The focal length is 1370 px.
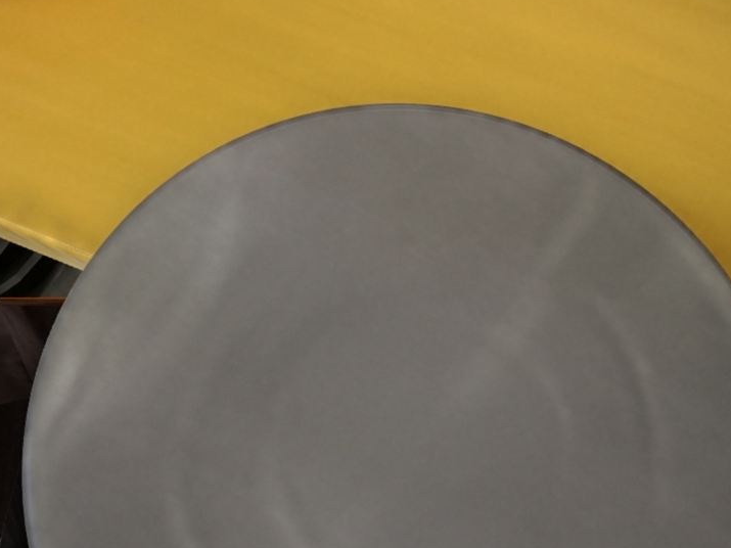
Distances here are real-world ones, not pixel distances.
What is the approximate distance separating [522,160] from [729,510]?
0.077 ft

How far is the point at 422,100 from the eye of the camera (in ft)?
0.598

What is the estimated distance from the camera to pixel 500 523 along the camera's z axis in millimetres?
75

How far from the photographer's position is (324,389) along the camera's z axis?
0.252 ft

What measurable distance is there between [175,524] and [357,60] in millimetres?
118

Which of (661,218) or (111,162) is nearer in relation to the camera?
(661,218)

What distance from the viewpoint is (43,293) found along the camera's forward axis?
0.422 m

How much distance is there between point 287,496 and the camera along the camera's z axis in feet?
0.245

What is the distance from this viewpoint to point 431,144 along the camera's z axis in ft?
0.272

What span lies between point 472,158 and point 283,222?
0.012 metres

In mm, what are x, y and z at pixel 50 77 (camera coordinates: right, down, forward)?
(-42, -27, 183)

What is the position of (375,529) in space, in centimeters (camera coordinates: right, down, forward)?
(0.1, 1.4, 7.4)

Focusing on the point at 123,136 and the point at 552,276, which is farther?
the point at 123,136

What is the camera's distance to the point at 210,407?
0.076 meters

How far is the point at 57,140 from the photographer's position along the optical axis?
0.180m

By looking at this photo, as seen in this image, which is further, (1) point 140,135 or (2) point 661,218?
(1) point 140,135

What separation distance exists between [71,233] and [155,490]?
10.7cm

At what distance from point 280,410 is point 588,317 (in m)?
0.019

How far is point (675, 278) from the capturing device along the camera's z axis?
8.1 cm

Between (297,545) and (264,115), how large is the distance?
0.114 meters

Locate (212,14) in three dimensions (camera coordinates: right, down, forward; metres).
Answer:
(-0.021, -0.035, 0.186)
